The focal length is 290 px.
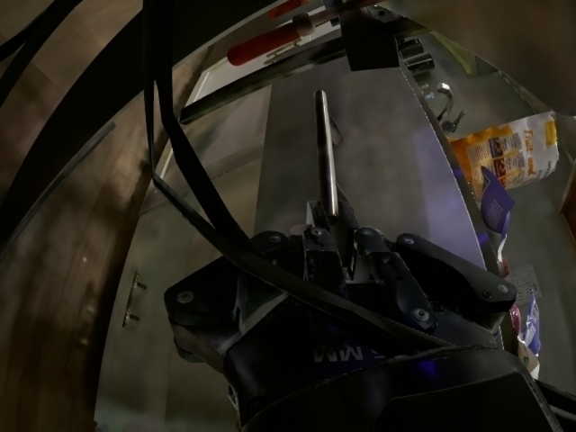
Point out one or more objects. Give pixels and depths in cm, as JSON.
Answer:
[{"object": "purple snack pack", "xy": [494, 190], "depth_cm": 27.8}]

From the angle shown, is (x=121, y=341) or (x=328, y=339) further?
(x=121, y=341)

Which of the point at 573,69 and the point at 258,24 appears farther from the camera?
the point at 258,24

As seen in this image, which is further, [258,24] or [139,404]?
[258,24]

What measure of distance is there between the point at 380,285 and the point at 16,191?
1.661ft

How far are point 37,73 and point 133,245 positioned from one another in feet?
2.212

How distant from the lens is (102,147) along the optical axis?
0.844 m

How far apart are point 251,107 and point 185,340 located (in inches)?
30.81

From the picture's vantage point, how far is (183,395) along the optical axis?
0.390m

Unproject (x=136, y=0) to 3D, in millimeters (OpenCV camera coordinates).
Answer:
(-786, -1117, 1092)

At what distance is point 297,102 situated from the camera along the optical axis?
309mm

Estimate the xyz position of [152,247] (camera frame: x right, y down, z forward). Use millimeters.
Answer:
(-333, 79, 668)

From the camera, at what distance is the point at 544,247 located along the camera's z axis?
696 mm

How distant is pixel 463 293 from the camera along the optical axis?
0.313 feet

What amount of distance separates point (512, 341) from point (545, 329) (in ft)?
2.241

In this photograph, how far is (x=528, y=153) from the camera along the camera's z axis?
44.4 centimetres

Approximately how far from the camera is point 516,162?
461 mm

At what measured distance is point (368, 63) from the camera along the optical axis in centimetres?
17.0
